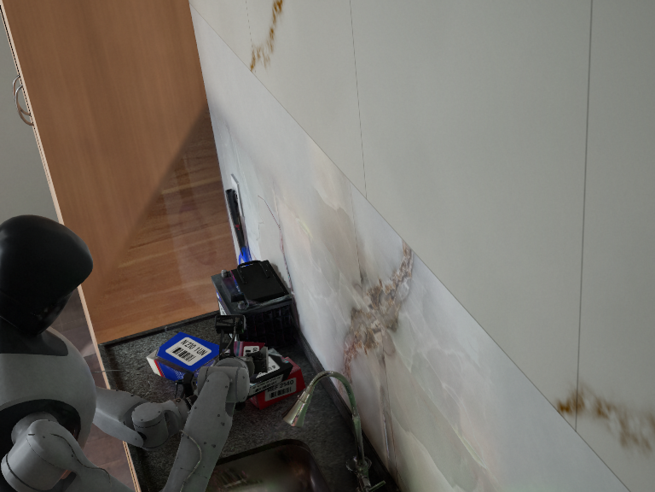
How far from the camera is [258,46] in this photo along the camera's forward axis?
2.44m

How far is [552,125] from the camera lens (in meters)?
1.20

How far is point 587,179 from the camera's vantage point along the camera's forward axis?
1.15 m

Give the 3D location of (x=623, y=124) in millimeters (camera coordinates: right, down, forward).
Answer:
(302, -124, 1054)

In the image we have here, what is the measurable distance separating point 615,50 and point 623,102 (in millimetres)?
52

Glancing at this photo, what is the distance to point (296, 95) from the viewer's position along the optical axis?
2.23 meters

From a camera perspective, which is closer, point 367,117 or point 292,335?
point 367,117

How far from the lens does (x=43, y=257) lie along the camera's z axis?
6.629ft

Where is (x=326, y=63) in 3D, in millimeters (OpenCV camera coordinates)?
(-2, -346, 1966)

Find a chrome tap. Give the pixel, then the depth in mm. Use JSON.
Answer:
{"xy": [300, 408], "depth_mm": 2208}

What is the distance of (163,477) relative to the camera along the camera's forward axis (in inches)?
97.99

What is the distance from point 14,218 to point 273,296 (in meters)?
0.93

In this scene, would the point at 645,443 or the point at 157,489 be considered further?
the point at 157,489

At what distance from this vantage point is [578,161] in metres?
1.16

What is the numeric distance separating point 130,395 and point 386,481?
0.68 meters

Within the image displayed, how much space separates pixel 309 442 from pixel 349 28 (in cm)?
115.0

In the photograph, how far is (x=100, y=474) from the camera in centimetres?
205.2
